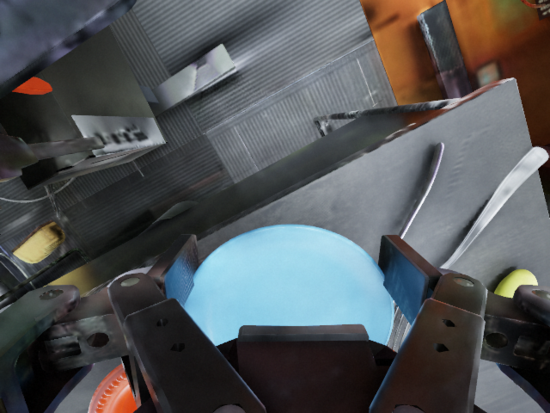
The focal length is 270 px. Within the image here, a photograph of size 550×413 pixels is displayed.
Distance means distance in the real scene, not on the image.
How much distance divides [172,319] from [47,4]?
0.203 meters

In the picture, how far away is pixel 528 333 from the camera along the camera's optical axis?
7.2cm

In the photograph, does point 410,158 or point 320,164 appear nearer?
point 410,158

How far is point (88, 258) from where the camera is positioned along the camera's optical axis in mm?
1048

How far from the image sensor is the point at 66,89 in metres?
0.399

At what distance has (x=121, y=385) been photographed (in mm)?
196

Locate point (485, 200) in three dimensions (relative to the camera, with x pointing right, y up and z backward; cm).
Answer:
(16.1, 0.4, -20.7)

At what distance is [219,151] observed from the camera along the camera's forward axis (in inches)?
36.69

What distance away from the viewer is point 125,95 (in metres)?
0.566

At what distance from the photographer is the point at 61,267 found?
1058 millimetres

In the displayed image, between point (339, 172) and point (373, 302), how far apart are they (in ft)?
0.330

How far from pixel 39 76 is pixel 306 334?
1.603 feet

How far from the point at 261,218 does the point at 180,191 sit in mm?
832

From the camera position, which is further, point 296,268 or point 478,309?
point 296,268

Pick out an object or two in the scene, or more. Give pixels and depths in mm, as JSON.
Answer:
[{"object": "silver utensil", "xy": [436, 158], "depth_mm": 187}, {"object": "silver fork", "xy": [531, 157], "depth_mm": 196}]

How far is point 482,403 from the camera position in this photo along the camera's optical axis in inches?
10.58

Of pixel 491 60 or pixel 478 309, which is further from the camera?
pixel 491 60

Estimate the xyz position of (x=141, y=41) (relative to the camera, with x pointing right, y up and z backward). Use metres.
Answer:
(-0.411, 0.506, -0.832)
